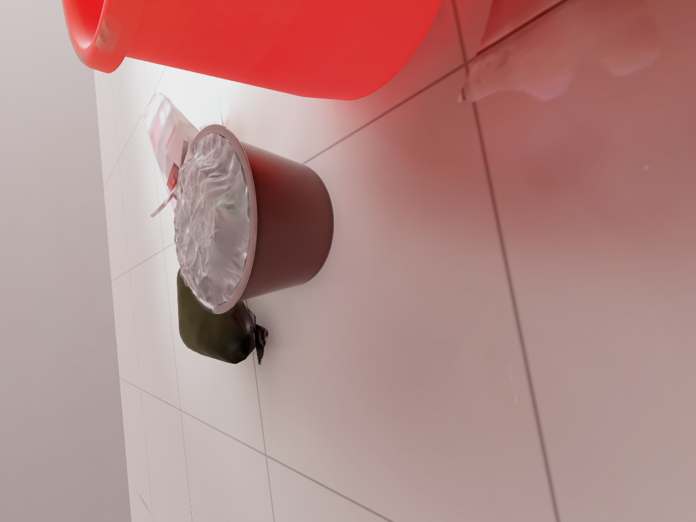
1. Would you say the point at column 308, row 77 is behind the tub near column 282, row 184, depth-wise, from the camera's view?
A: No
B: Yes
A
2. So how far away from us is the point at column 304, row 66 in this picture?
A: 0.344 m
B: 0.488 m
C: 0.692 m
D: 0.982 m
A
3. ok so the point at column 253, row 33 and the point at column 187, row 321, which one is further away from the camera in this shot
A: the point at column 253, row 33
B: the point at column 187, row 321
B
